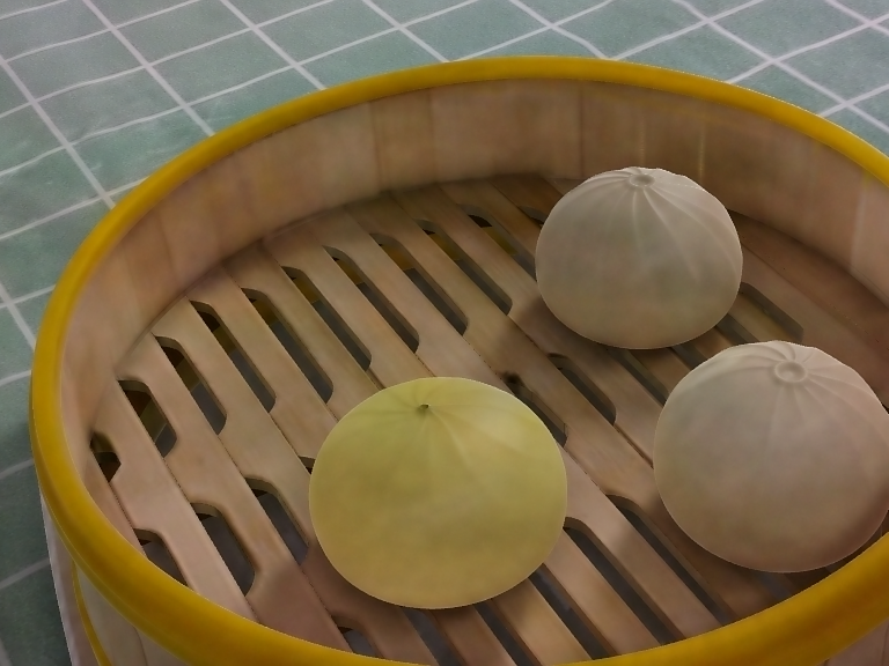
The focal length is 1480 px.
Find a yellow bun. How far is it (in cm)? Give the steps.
Position in the image: (455, 452)
Edge pixels: (309, 493), (566, 493)
Span in the image = 566 - 309 = 257 px
Physical span ~ 5.3 cm
Depth = focal length * physical span / span in the image = 1480 * 5.3 / 257 = 30.5 cm
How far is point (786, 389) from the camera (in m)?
0.299
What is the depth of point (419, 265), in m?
0.410
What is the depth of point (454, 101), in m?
0.422
